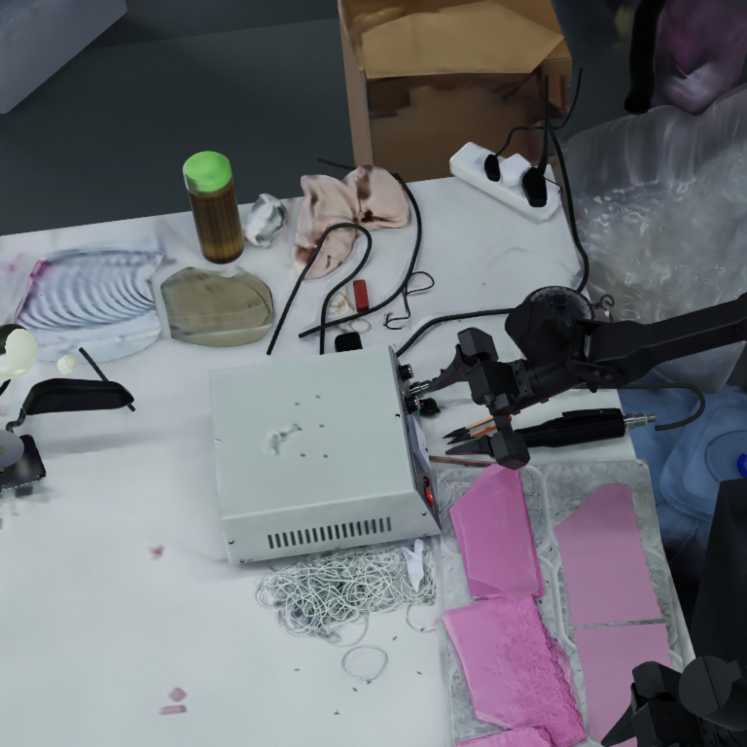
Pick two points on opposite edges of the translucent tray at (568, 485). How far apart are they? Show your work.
Physical size ≈ 17.9 cm
Edges: (537, 610), (669, 587)
Apparent size = √((669 - 537)² + (610 - 587)²) = 134 px
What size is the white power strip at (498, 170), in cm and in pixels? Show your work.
Physical size ≈ 20.1 cm
Edges: (459, 150), (561, 203)
Apparent size = √((561 - 459)² + (203 - 150)²) = 115 px
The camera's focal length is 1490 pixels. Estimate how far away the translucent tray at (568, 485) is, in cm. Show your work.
Depth = focal length · physical size / apparent size = 1490 · 17.9 / 134 = 199.0 cm
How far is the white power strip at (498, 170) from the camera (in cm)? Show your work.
Depth = focal length · physical size / apparent size = 1490 · 20.1 / 115 = 260.4 cm
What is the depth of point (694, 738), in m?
1.45
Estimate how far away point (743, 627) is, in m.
2.14
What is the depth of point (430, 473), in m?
2.11
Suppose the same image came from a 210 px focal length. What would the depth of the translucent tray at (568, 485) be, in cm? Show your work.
Depth = focal length · physical size / apparent size = 210 · 17.9 / 134 = 28.1 cm
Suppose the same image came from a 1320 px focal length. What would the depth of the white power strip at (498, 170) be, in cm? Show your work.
Depth = focal length · physical size / apparent size = 1320 · 20.1 / 115 = 230.7 cm
